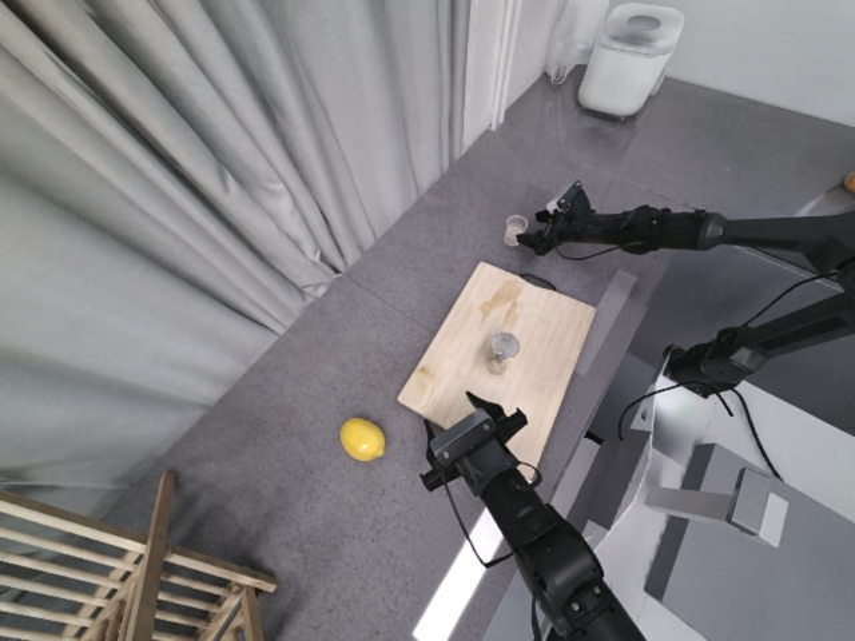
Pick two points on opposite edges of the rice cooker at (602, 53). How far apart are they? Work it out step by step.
True size ≈ 36.3 cm
Edge pixels: (550, 41), (666, 68)
Size in pixels = √((666 - 550)² + (68 - 41)²) = 119 px
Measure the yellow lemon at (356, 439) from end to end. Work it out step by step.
True size ≈ 7.6 cm
Edge pixels: (340, 439), (384, 439)
Size in pixels = 384 - 340 = 44 px
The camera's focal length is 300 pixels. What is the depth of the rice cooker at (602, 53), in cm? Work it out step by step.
Distance from the camera = focal length × true size / size in pixels = 300 × 36.3 / 119 = 91.5 cm
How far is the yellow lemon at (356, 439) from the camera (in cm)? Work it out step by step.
Distance from the camera = focal length × true size / size in pixels = 300 × 7.6 / 44 = 51.8 cm
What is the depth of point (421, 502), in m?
0.529
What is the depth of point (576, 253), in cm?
73.5
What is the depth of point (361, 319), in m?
0.691
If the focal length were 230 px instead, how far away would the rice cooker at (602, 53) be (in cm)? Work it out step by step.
Distance from the camera = focal length × true size / size in pixels = 230 × 36.3 / 119 = 70.2 cm
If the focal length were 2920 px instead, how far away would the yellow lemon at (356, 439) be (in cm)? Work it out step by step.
Distance from the camera = focal length × true size / size in pixels = 2920 × 7.6 / 44 = 504.4 cm
